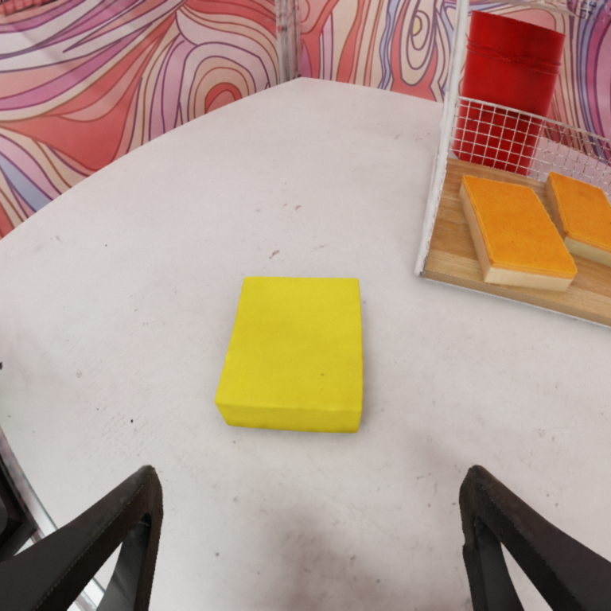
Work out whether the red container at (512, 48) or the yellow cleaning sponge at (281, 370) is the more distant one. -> the red container
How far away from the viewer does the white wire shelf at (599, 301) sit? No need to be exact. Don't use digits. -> eight inches
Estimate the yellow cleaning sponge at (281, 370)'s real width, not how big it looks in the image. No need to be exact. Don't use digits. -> three inches
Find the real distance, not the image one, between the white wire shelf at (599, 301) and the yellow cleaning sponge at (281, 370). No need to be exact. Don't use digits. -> nine inches
